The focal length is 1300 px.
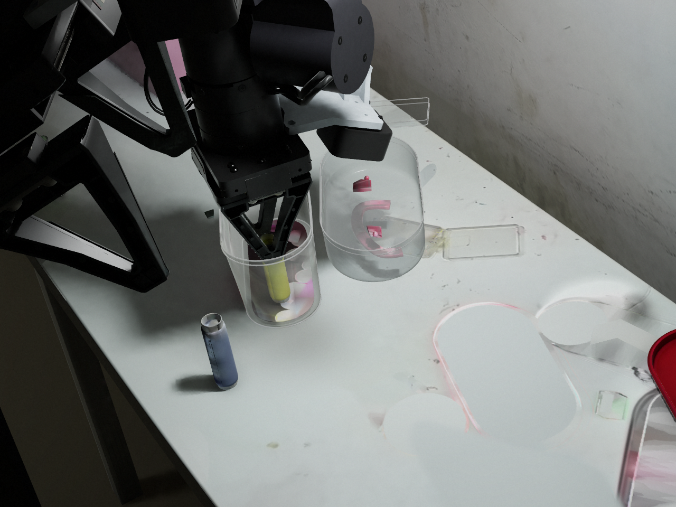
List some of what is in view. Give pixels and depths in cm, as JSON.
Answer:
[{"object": "clear plastic container", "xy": [389, 235], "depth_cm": 99.4}]

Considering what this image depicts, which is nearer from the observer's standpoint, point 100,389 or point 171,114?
point 171,114

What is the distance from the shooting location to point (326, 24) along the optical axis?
0.782 m

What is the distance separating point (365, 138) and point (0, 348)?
4.948 ft

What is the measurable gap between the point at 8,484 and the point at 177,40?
1.662 ft

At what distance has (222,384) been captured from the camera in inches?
36.16

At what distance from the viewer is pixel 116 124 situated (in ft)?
1.959

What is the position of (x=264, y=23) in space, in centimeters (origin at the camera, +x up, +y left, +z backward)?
(14.2, 4.5, -80.3)

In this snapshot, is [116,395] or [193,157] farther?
[116,395]

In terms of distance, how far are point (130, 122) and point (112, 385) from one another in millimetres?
1597

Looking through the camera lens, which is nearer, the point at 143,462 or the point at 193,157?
the point at 193,157

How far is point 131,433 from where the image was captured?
6.715 feet

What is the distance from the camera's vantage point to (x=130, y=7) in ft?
1.560

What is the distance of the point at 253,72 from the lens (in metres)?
0.846

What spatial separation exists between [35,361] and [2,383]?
68mm

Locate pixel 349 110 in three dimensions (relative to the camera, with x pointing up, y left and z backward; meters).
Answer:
(0.099, -0.008, -0.903)

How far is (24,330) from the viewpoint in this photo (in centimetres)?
229.3

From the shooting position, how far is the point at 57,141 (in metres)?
0.479
